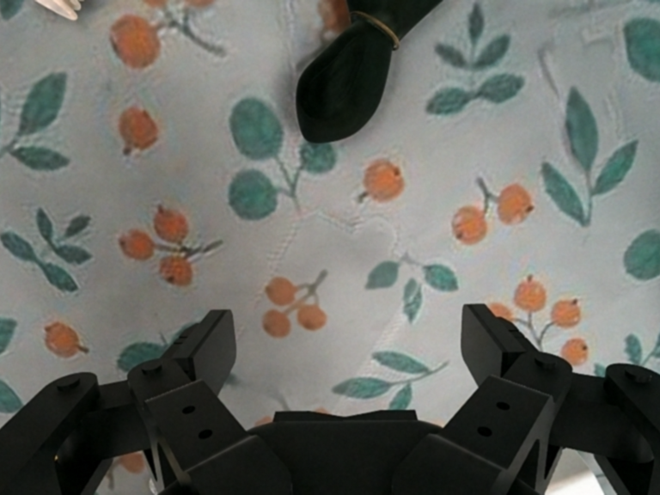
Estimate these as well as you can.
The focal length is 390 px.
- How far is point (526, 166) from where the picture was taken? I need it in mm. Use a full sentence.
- The camera is separated from point (526, 166) by 230 millimeters.
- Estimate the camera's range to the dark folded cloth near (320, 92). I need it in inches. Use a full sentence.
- In this image, the depth of the dark folded cloth near (320, 92) is roughly 7.7 inches.
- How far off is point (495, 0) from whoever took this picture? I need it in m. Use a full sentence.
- The camera sees point (495, 0) at a depth of 0.212 meters.
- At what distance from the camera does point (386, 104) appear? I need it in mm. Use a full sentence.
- From the viewpoint of this photo, point (386, 104) is 226 millimeters away.
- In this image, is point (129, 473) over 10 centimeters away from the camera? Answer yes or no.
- Yes
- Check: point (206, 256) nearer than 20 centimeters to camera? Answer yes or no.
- No
